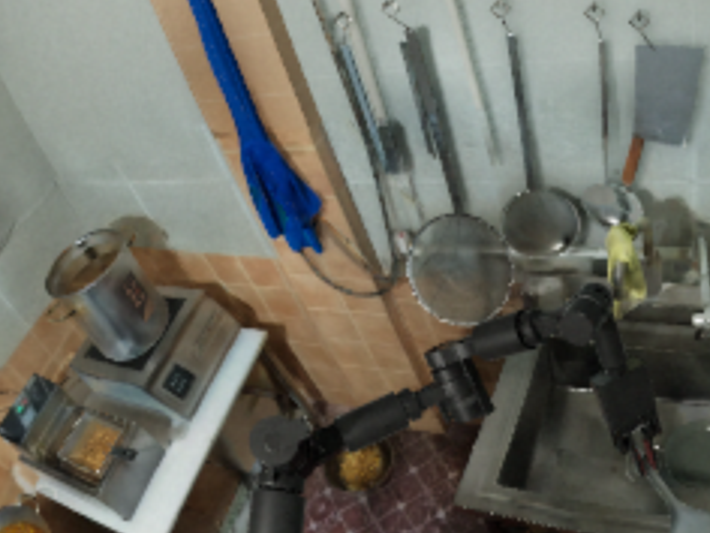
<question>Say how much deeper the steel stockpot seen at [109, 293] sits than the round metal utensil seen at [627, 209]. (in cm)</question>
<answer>about 49 cm</answer>
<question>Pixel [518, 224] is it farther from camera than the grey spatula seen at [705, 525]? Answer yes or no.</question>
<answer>yes</answer>
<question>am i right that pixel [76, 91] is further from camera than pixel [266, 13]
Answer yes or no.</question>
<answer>yes</answer>
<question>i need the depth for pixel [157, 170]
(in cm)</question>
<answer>about 184 cm</answer>
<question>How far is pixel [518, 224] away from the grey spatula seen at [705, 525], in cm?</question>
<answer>about 77 cm</answer>
